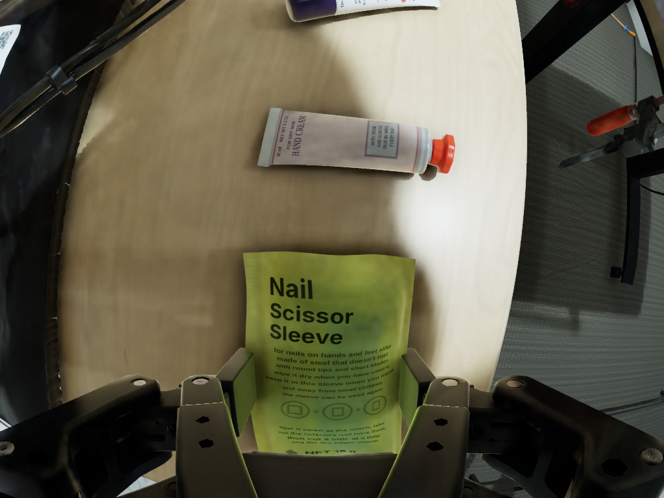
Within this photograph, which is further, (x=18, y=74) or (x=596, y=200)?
(x=596, y=200)

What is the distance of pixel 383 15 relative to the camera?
137 millimetres

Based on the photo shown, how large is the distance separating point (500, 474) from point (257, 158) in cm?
139.7

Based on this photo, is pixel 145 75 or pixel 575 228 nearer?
pixel 145 75

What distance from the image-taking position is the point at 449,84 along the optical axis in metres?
0.138

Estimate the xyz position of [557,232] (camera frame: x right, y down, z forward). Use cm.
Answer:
(78.2, -5.7, 91.9)

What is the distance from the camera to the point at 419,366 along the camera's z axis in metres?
0.103

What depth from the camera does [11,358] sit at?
112mm

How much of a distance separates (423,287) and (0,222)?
0.234m

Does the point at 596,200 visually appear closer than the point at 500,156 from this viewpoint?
No

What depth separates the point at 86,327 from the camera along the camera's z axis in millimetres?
133

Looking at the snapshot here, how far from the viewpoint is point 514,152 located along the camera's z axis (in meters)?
0.139

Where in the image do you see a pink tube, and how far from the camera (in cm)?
(280, 139), 13.0 cm

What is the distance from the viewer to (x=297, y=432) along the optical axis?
0.369 feet

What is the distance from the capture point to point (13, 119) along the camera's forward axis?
6.6cm

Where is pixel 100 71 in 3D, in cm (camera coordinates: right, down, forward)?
(-13.2, -10.2, 12.9)

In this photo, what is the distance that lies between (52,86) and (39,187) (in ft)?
0.244
